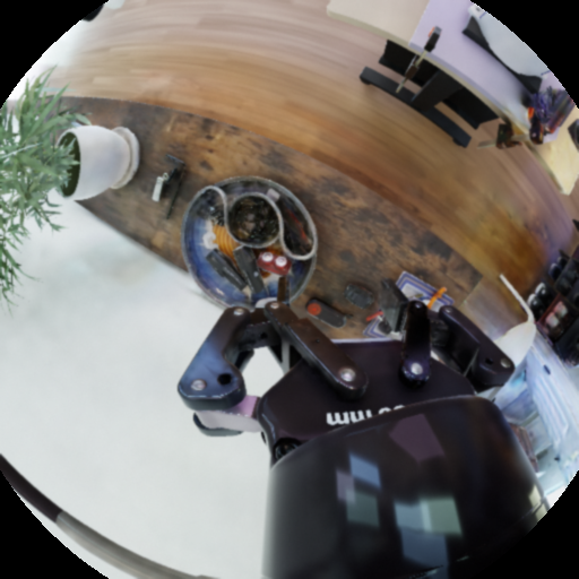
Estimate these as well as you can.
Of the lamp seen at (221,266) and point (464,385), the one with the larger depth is the lamp seen at (221,266).
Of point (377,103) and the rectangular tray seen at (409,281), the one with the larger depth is point (377,103).
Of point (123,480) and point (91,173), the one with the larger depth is point (91,173).
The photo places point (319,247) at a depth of 17.4 inches.
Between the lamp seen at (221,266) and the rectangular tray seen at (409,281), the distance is 14.6 inches.
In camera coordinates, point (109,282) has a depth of 15.4 inches.
